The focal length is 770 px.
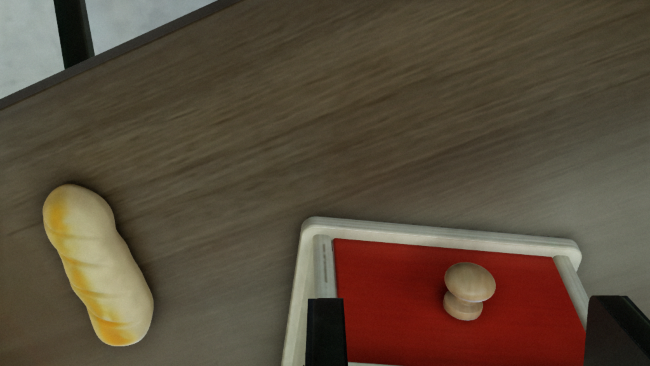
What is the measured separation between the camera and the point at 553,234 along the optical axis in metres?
0.403

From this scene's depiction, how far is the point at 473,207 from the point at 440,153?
38 mm

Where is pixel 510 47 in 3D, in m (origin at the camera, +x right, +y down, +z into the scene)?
(0.082, -0.060, 0.343)

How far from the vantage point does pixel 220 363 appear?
1.468 ft

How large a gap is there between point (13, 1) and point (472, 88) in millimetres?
878

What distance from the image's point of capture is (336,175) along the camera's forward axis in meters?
0.377

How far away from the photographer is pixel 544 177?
1.255 ft

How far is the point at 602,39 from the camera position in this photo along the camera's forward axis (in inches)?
13.47

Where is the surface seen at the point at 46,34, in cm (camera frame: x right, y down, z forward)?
(-38.9, -20.7, 107.9)

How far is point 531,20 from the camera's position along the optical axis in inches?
13.23

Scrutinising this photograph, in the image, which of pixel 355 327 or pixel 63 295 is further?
pixel 63 295

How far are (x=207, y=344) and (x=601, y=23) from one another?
0.876 ft

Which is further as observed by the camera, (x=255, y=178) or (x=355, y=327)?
(x=255, y=178)

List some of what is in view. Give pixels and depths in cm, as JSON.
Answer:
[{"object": "bread roll", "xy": [72, 215], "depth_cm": 35.9}]

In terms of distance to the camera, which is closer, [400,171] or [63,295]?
[400,171]

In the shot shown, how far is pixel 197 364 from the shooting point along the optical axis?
0.447 metres

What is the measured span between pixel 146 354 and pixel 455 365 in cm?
19.7

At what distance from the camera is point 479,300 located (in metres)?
0.337
